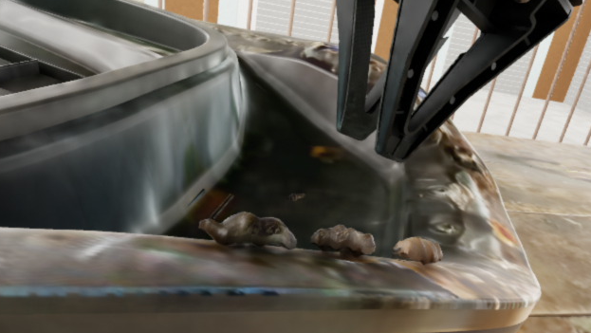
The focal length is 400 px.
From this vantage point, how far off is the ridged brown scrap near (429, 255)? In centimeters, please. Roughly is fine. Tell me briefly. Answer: It's roughly 11 cm from the lens.
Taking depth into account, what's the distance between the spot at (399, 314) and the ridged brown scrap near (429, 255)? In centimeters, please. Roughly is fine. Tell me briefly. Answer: Looks like 3 cm.
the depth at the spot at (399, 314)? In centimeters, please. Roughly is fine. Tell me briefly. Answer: About 9 cm from the camera.
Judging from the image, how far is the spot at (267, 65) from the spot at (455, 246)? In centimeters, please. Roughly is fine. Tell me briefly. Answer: That's roughly 23 cm.
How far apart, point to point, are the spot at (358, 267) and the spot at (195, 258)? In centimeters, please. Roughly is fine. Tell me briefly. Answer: Straight line: 4 cm.
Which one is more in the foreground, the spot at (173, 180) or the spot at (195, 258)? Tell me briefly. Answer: That's the spot at (195, 258).
